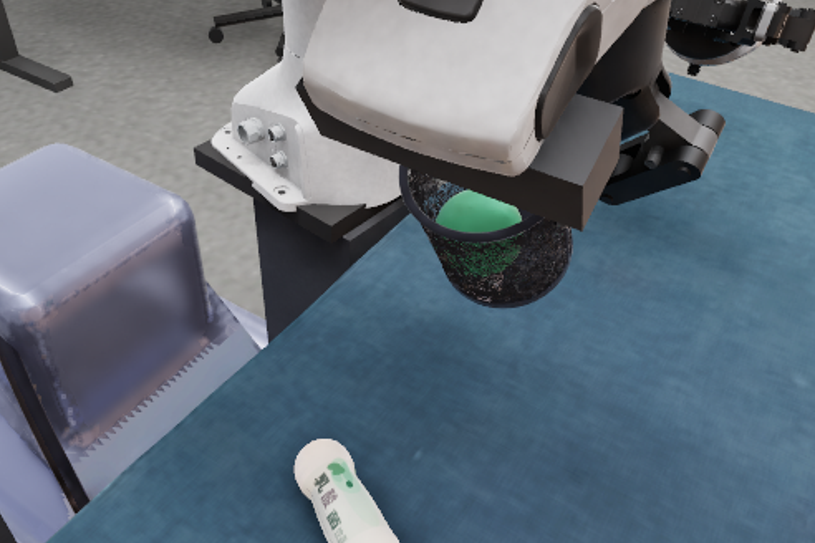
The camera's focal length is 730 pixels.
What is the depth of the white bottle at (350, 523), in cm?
43.1
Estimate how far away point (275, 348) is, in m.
0.586
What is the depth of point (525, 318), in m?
0.621
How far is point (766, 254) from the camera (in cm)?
69.8
